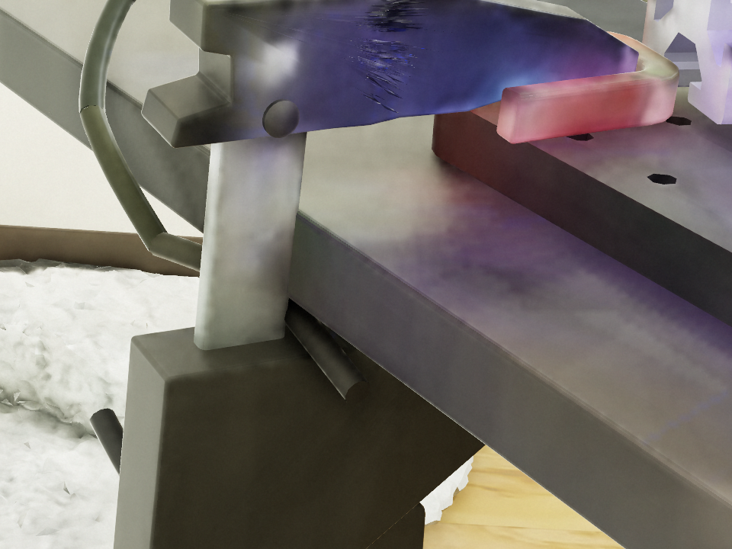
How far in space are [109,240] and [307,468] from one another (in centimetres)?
169.1

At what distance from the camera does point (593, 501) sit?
0.334 metres

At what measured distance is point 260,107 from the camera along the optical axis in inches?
14.90

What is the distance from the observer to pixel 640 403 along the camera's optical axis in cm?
33.4

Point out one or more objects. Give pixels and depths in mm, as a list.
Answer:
- cord (96, 110): 450 mm

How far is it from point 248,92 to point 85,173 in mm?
1715

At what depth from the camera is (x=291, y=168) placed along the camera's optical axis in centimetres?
39.5

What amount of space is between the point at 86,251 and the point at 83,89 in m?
1.657

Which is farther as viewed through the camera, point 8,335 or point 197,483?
point 8,335

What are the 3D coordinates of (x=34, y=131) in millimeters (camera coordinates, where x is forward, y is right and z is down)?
(2052, -325, -140)

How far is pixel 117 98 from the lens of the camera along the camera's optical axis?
459mm

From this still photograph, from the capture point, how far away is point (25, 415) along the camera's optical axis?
192.7cm

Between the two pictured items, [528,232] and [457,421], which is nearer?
[457,421]

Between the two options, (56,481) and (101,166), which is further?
(56,481)

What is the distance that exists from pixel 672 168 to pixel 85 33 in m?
0.161

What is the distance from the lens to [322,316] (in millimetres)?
398

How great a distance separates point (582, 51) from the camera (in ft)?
1.357

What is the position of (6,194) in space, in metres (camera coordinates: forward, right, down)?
(2.077, -0.357, -0.079)
